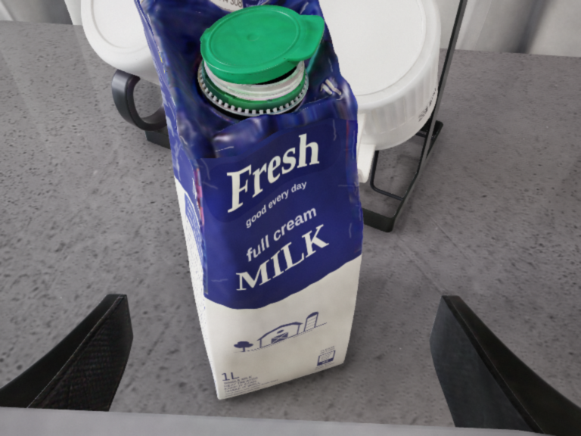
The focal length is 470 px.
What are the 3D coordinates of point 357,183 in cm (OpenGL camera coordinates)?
(2.3, 1.2, -16.3)

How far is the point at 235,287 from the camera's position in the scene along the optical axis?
0.162m

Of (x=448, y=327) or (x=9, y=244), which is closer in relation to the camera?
(x=448, y=327)

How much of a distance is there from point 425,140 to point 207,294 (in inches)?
8.80

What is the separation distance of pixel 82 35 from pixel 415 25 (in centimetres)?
44.0

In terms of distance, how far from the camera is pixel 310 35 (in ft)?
0.417

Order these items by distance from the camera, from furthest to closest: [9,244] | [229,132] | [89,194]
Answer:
[89,194] > [9,244] > [229,132]

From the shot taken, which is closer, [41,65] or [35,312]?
[35,312]

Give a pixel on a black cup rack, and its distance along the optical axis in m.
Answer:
[373,220], 0.337 m

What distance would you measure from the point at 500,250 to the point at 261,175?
0.248m

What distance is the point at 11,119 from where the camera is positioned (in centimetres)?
42.5

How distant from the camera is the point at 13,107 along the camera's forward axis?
0.438m

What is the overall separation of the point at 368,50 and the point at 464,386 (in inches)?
6.30

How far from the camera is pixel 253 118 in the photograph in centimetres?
13.3

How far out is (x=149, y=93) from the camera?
1.494 feet

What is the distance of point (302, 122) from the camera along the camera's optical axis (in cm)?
13.9

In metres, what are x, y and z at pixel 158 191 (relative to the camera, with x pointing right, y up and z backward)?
(-0.102, 0.021, -0.366)

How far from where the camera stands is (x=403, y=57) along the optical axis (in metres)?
0.223
